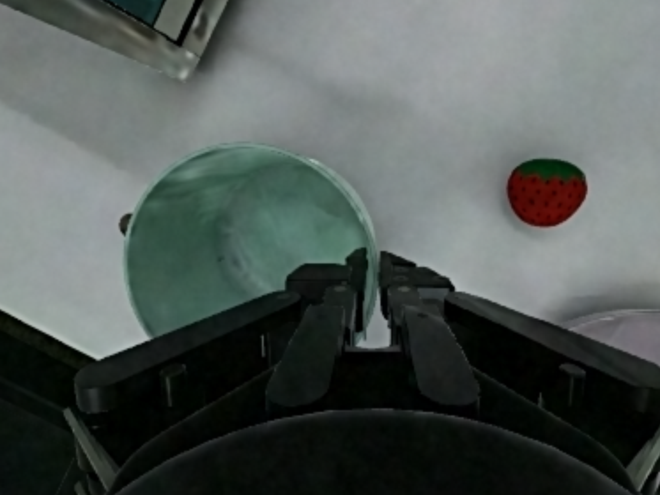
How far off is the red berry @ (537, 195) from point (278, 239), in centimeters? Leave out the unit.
17.0
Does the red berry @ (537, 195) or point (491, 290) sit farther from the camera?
point (491, 290)
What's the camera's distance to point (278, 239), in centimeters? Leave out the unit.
25.1
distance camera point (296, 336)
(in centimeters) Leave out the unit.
8.1
